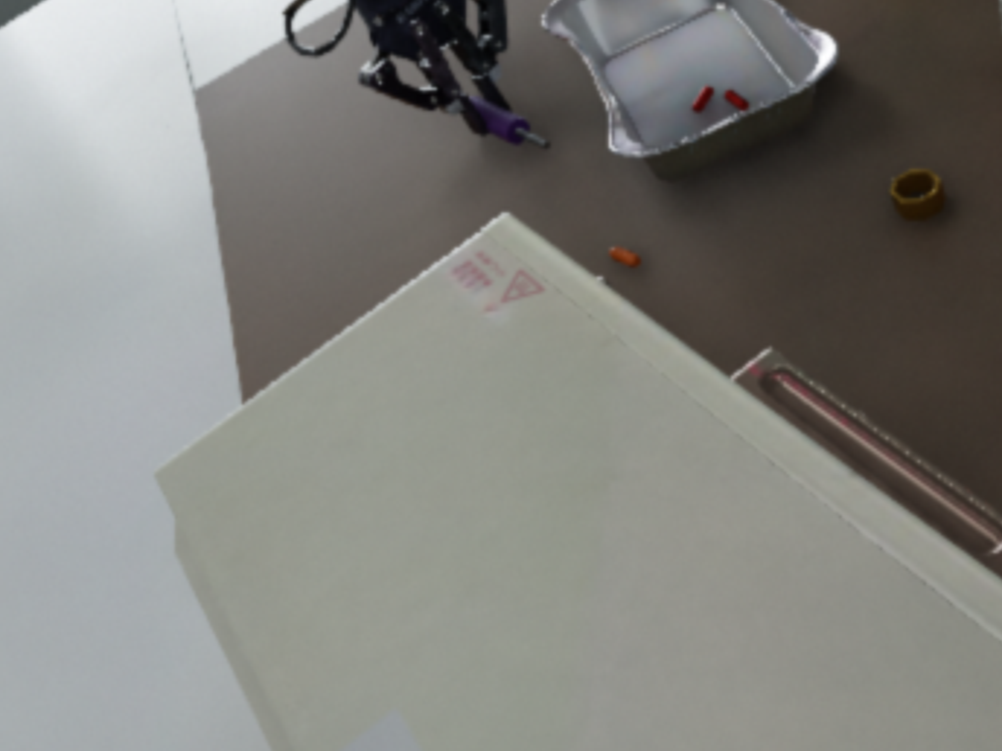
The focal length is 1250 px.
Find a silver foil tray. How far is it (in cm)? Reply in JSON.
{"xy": [656, 27], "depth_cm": 96.5}
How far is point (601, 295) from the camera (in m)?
0.51
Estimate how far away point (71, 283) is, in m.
1.12
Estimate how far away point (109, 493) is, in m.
0.89
